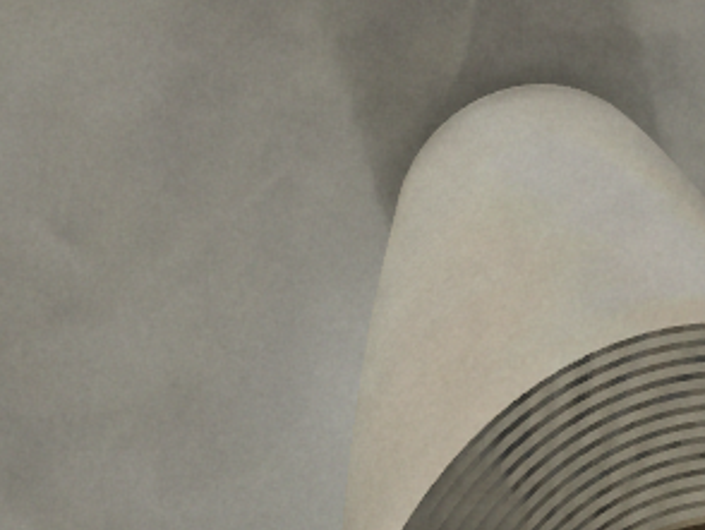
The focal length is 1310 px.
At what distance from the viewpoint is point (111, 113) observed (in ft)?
1.269

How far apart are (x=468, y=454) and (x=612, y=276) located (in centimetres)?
3.1

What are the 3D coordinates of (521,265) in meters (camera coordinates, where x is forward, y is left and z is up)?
(0.154, -0.020, 0.000)

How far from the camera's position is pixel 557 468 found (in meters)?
0.120

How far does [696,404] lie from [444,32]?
27.0cm

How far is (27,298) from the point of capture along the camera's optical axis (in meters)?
0.399

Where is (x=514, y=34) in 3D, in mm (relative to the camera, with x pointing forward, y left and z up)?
(378, -47, 67)

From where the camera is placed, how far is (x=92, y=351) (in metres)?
0.402

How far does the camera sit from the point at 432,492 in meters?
0.115

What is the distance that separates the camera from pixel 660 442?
0.121 meters

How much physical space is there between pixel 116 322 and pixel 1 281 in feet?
0.122

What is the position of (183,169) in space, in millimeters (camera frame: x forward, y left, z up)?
(390, 51, 29)

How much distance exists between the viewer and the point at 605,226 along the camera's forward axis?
0.163m

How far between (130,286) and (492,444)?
292mm

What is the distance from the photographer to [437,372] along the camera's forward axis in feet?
0.448

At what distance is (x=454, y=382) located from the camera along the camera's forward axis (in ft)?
0.423

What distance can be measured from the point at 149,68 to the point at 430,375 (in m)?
0.264

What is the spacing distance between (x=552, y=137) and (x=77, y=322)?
0.186m
